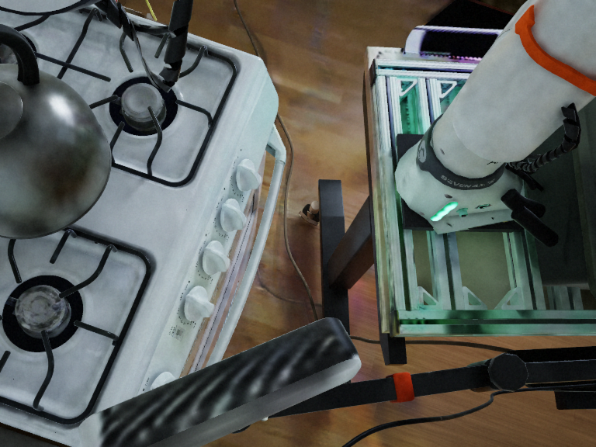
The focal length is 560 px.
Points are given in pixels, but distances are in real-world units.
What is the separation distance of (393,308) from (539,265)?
0.27 meters

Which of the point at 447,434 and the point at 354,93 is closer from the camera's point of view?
the point at 447,434

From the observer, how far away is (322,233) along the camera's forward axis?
1.63 m

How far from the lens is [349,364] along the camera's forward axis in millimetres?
343

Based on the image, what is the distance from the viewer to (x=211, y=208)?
809 mm

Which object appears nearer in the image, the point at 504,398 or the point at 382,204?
the point at 382,204

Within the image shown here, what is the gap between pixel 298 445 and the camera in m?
1.57

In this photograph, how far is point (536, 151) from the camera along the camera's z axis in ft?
3.22

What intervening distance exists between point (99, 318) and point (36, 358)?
0.293ft

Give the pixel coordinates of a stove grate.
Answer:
(189, 46)

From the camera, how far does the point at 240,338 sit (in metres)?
1.64

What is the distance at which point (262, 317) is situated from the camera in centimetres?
166.9

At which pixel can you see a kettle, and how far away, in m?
(45,181), 0.587 m

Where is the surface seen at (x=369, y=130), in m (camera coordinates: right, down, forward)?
(0.134, -0.175, 1.054)

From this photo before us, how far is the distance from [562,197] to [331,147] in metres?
1.06

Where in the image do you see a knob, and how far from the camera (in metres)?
(212,254), 0.798 metres

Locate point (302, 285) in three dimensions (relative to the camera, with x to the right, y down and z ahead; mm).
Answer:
(13, 189, 1716)

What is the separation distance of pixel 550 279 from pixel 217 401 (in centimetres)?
73.8

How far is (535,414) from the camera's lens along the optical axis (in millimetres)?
1681

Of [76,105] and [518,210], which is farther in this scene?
[518,210]
